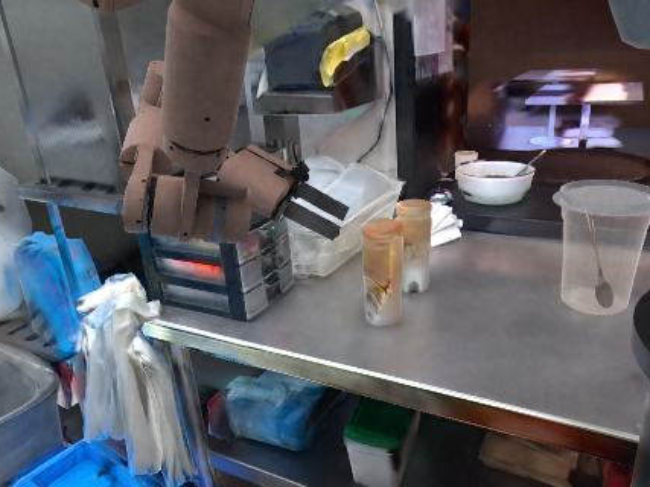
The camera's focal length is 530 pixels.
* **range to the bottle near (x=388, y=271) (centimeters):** 83.5
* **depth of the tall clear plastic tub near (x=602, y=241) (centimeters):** 79.7
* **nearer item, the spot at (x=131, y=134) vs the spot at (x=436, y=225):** spot at (x=131, y=134)
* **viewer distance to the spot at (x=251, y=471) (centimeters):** 105.5
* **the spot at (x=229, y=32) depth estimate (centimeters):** 44.9
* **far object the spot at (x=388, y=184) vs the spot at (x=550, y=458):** spot at (x=388, y=184)
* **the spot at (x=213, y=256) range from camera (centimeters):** 91.1
